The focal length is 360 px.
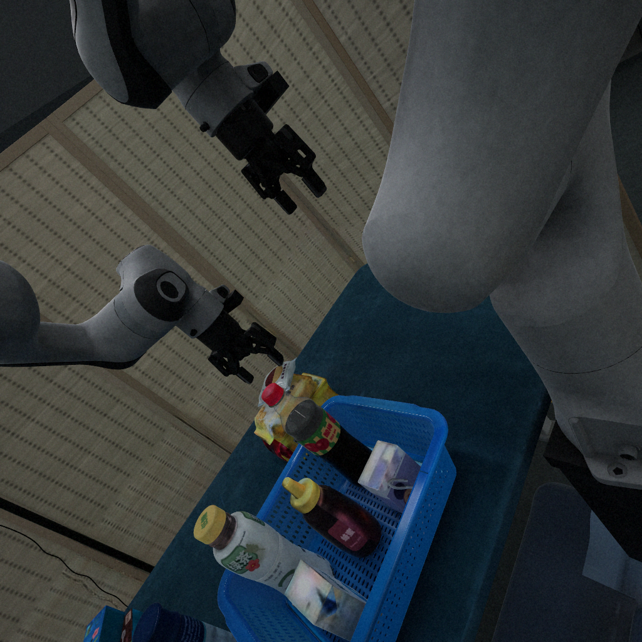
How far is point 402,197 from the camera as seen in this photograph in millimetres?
217

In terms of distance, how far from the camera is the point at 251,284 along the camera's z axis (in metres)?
1.452

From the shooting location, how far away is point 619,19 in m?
0.156

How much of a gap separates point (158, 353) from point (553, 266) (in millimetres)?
1289

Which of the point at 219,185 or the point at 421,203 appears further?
the point at 219,185

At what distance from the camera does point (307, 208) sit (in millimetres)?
1508

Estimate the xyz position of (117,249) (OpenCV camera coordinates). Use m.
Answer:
(-0.686, -0.240, 1.229)

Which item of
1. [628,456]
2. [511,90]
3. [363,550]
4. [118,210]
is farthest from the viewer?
[118,210]

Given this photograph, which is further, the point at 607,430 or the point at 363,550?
the point at 363,550

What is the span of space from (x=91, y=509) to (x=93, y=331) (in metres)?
0.985

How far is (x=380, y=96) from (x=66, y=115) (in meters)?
0.965

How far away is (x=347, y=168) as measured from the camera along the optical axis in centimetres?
128.1

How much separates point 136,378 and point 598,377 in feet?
4.349

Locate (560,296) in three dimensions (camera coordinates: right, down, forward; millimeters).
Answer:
(190, -20, 289)

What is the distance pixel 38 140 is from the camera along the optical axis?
43.61 inches

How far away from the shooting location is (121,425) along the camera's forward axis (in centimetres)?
126.4

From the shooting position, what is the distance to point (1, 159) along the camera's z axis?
3.515ft
